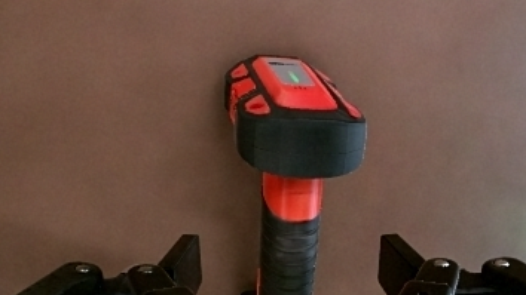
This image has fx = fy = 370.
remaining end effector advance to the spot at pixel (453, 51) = 5.8 in.
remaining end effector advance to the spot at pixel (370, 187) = 5.2 in.
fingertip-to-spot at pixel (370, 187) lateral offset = Right 2.6 in.
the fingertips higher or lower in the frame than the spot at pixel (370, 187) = Lower.
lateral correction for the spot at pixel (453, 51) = Right.
